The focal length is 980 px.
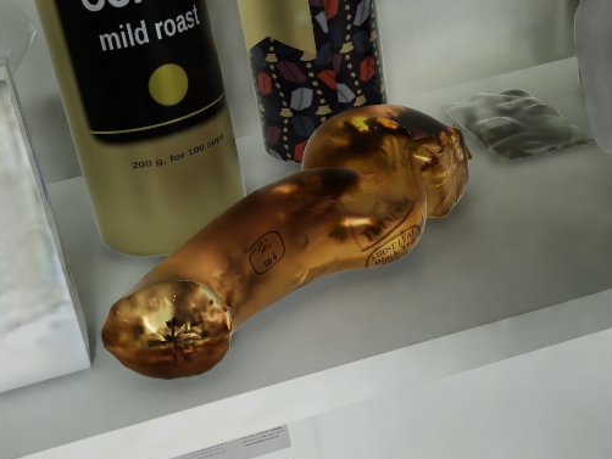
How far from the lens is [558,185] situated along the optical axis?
458 mm

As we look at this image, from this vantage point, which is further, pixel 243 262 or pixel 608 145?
pixel 243 262

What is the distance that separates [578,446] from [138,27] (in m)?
0.521

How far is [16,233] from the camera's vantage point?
0.348 metres

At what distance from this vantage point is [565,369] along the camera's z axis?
728 mm

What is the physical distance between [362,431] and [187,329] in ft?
1.256

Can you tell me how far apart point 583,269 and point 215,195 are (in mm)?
168

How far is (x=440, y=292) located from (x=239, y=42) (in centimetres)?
23.9

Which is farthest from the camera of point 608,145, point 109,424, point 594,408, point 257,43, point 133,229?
point 594,408

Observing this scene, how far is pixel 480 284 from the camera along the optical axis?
389 millimetres

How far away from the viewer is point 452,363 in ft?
1.199

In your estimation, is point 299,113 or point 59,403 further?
point 299,113

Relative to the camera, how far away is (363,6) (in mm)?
504

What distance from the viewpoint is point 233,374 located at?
359mm

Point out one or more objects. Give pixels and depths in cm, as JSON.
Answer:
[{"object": "sachet", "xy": [502, 116], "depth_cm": 53.4}]

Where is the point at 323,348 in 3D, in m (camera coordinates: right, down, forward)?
(0.007, 0.045, 0.365)

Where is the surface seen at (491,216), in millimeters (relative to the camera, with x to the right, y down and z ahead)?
(84, -6, 441)

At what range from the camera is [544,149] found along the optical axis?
492 mm
